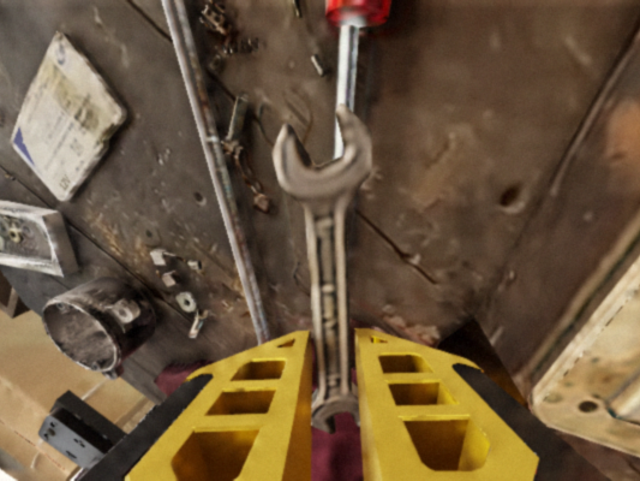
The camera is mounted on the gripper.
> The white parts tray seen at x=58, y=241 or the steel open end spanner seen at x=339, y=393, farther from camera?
white parts tray
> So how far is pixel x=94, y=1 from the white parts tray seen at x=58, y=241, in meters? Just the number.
0.149
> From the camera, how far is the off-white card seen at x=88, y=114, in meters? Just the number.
0.149
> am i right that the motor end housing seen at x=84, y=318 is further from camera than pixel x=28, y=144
yes
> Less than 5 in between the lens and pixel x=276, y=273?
no
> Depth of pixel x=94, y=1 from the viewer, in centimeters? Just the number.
13.1
